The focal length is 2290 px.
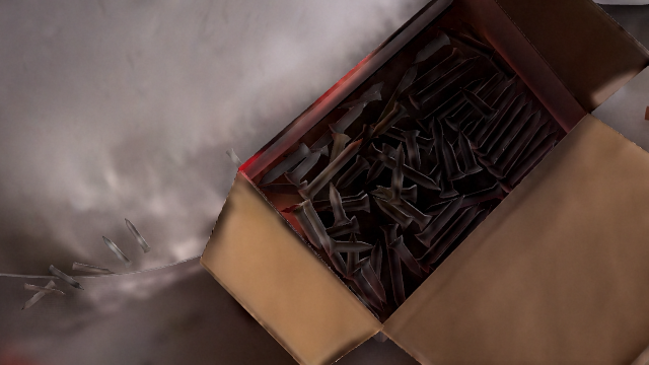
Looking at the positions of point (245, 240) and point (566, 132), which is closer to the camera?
point (245, 240)

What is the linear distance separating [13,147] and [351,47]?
10.2cm

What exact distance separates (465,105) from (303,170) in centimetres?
5.0

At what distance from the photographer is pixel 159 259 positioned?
2.116 feet

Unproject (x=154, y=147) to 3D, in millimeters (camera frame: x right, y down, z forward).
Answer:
(-49, -10, 657)

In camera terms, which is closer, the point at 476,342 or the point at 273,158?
the point at 476,342

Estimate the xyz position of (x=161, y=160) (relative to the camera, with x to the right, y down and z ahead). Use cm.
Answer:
(-4.7, -0.6, 65.6)

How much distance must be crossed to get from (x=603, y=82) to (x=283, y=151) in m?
0.094

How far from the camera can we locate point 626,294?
60.0 centimetres

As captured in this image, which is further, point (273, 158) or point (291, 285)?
point (273, 158)

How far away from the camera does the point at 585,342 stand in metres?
0.595

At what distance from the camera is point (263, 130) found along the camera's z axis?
0.659 m

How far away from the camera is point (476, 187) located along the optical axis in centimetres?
64.1

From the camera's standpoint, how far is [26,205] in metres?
0.652

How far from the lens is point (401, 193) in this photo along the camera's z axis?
0.634 meters

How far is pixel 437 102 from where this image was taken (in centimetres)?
64.7

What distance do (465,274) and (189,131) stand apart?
0.098 m

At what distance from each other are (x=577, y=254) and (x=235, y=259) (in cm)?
9.1

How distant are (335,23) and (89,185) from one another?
0.086 m

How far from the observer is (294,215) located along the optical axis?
629 millimetres

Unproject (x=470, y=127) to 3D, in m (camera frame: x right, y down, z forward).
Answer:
(0.041, -0.016, 0.642)
